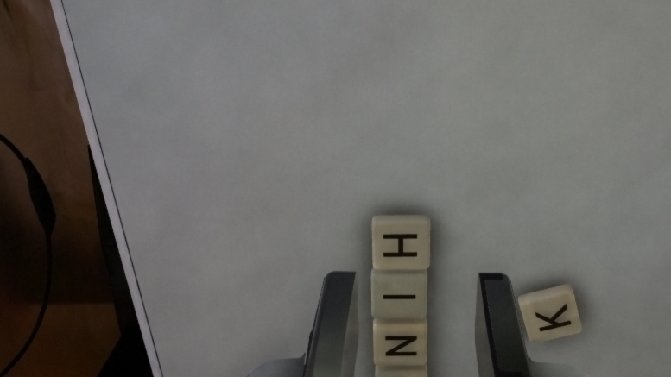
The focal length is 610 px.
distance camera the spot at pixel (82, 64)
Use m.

0.177

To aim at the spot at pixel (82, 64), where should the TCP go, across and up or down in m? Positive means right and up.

-0.098, +0.042

